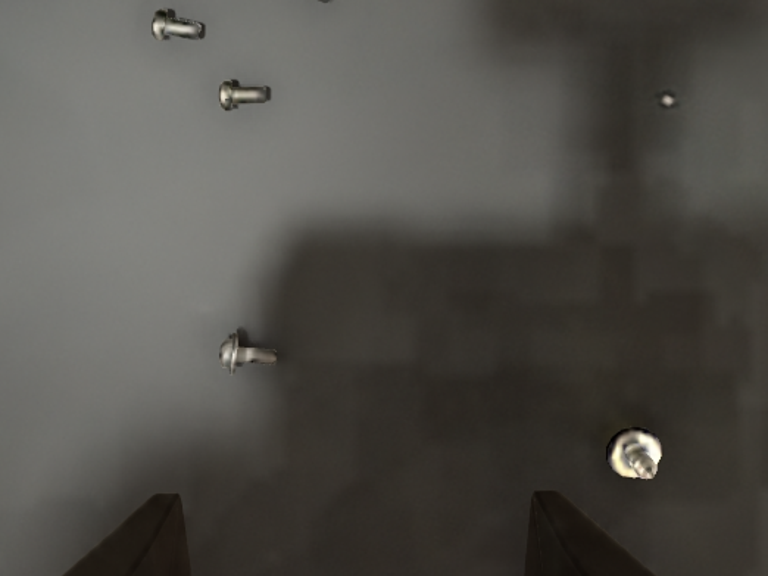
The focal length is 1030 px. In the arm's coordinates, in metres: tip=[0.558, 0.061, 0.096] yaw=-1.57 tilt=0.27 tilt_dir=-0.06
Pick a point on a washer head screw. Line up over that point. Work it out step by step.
Washer head screw: pixel (267, 355)
Where the gripper would land: (349, 353)
Offset right in the picture ≈ -0.015 m
Offset up in the picture ≈ 0.001 m
Picture right, in the arm's axes = (cos(yaw), sin(yaw)) = (cos(-1.57), sin(-1.57)) = (0.001, -1.000)
Picture up, in the arm's axes = (-sin(yaw), cos(yaw)) = (1.000, 0.001)
Move = offset right × picture right + offset up × picture up = -0.015 × (0.001, -1.000) + 0.001 × (1.000, 0.001) = (0.001, 0.015) m
Target = tip + move = (0.558, 0.061) + (0.001, 0.015) = (0.559, 0.076) m
Length of the move = √(0.001² + 0.015²) = 0.015 m
Lined up before moving (within 0.02 m)? 0.015 < 0.02, so yes
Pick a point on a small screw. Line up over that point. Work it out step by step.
Small screw: pixel (250, 95)
Where the gripper would land: (349, 353)
Offset right in the picture ≈ -0.016 m
Offset up in the picture ≈ 0.047 m
Picture right, in the arm's axes = (cos(yaw), sin(yaw)) = (cos(-1.57), sin(-1.57)) = (0.001, -1.000)
Picture up, in the arm's axes = (-sin(yaw), cos(yaw)) = (1.000, 0.001)
Move = offset right × picture right + offset up × picture up = -0.016 × (0.001, -1.000) + 0.047 × (1.000, 0.001) = (0.047, 0.016) m
Target = tip + move = (0.558, 0.061) + (0.047, 0.016) = (0.605, 0.077) m
Length of the move = √(0.047² + 0.016²) = 0.050 m
Lined up before moving (within 0.02 m)? 0.050 ≥ 0.02, so no
